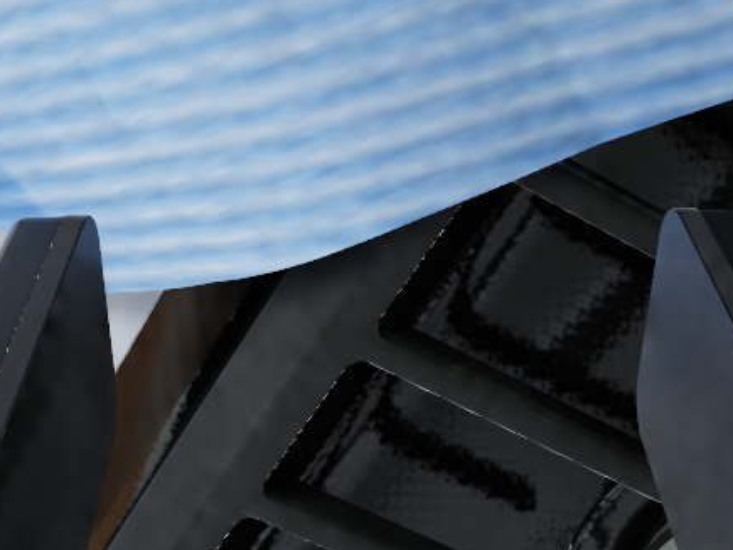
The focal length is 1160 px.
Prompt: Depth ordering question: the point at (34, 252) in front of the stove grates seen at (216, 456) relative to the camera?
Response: yep

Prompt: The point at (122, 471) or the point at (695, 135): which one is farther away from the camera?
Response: The point at (122, 471) is deeper.

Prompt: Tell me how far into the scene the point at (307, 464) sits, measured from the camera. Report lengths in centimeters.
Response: About 33.7 cm.

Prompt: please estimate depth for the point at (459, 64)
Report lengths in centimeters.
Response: The depth is 20.3 cm.

